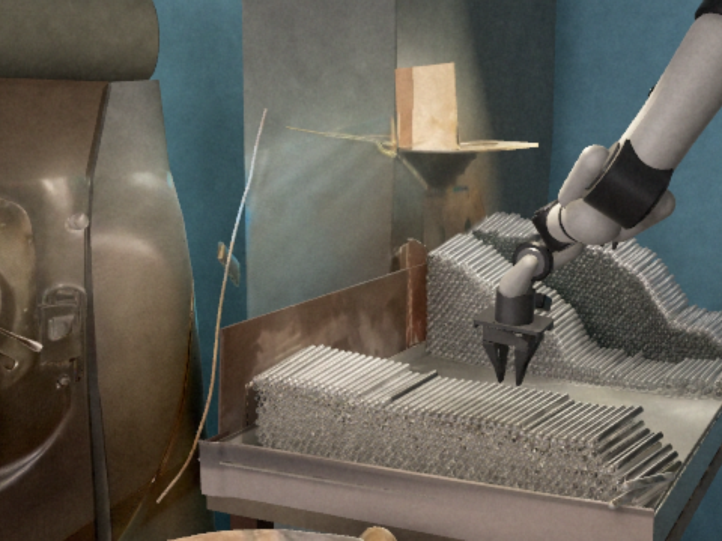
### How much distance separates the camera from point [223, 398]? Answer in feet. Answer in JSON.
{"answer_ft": 4.4}

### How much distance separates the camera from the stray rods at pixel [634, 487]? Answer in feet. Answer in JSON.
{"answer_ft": 3.6}

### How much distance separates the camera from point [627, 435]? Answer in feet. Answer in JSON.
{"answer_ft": 4.1}

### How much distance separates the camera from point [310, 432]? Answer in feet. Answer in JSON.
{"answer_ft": 4.4}

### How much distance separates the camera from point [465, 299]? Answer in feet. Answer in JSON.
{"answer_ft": 6.1}

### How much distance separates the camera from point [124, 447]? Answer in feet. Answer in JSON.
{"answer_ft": 6.3}

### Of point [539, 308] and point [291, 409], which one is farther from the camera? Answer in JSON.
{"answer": "point [539, 308]"}

